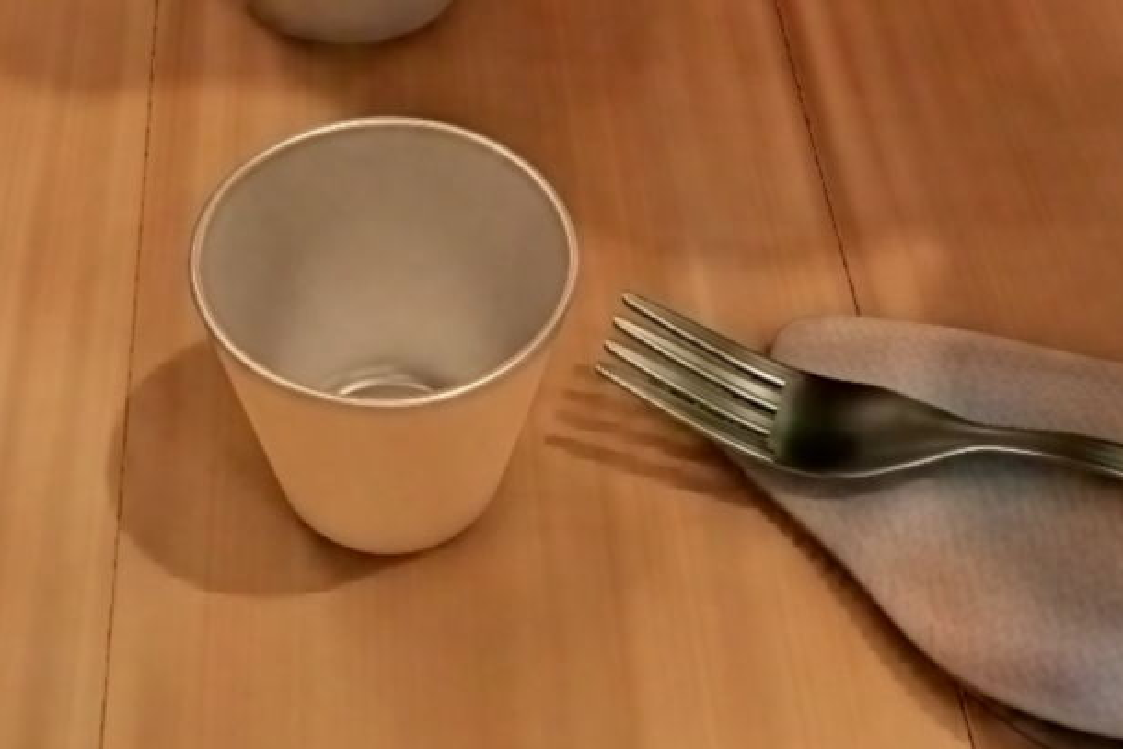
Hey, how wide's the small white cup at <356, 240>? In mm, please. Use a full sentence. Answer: The estimated width of the small white cup at <356, 240> is 64 mm.
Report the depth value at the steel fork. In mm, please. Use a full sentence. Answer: In camera coordinates, the steel fork has a depth of 322 mm.
